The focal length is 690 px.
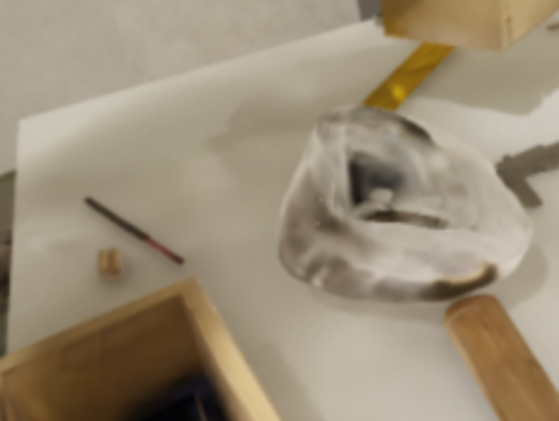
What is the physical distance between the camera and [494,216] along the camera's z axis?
391 mm

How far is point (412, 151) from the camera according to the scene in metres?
0.510

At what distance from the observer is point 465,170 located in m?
0.428

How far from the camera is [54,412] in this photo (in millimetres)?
348

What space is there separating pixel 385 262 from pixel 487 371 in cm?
7.6

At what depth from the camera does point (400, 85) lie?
2.286ft

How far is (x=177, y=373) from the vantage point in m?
0.369

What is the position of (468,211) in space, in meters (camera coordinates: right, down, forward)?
(0.137, 0.001, 0.496)

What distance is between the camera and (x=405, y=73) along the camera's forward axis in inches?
28.25

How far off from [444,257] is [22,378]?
221mm

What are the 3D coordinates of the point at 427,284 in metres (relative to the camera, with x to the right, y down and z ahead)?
(0.080, 0.040, 0.374)

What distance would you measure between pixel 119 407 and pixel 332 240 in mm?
145

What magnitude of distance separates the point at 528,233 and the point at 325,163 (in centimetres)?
13.4

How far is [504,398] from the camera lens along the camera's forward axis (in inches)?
13.38

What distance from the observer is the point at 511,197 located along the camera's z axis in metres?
0.409

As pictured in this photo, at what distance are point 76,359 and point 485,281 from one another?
217 mm

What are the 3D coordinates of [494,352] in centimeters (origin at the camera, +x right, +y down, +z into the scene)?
(11.2, 7.4, 36.1)
